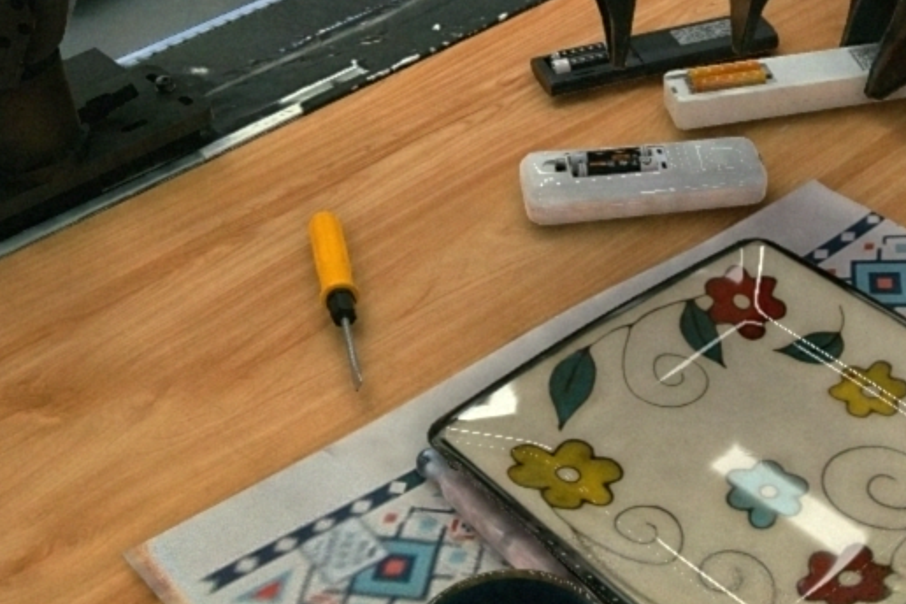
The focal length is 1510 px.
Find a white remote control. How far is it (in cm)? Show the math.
Position in the image: (710, 169)
Endpoints: (521, 189), (765, 171)
Apparent size = sqrt((765 - 521)^2 + (189 - 171)^2) = 245 px
Physical size: about 13.2 cm
Distance from the camera = focal length * physical size / apparent size = 1510 * 13.2 / 245 = 81.4 cm
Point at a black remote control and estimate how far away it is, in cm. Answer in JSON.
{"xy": [664, 41], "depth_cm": 93.0}
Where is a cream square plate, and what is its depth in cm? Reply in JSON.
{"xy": [813, 532], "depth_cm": 62.8}
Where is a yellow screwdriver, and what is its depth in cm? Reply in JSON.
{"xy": [345, 292], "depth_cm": 74.6}
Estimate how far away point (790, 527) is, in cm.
63.0
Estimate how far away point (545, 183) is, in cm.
80.1
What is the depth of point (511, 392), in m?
0.68
